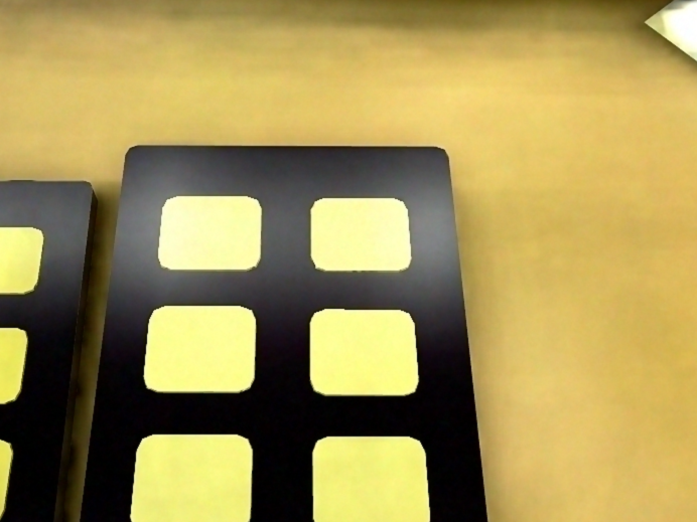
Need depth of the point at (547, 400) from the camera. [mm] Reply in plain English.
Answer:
Somewhere near 123 millimetres.
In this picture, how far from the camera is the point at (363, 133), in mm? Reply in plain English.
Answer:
It's 144 millimetres away.
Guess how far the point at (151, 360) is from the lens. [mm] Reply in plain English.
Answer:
Roughly 96 millimetres.
